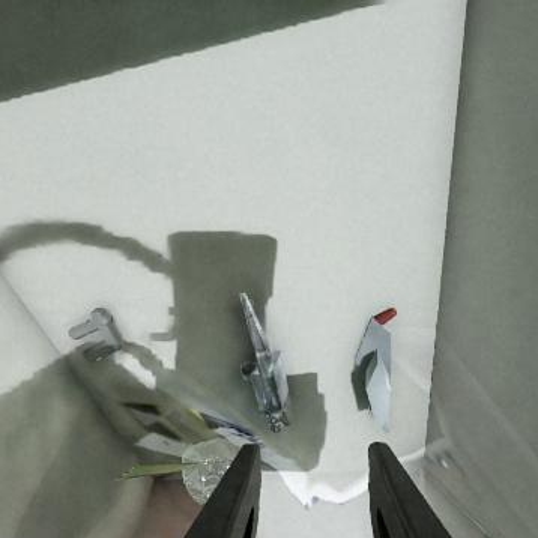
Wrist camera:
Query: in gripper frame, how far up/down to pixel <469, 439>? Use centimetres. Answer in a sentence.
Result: Move 4.5 cm down.
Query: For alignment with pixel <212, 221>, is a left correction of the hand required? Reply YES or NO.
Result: YES
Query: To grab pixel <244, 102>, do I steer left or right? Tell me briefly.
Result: From what I can see, left.
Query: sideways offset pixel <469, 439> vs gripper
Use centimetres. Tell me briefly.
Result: Roughly 7.9 cm to the right for pixel <469, 439>.
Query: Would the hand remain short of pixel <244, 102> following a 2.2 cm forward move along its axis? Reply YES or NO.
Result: YES
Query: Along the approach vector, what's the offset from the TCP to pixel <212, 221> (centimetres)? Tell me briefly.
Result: Estimated 5.6 cm.
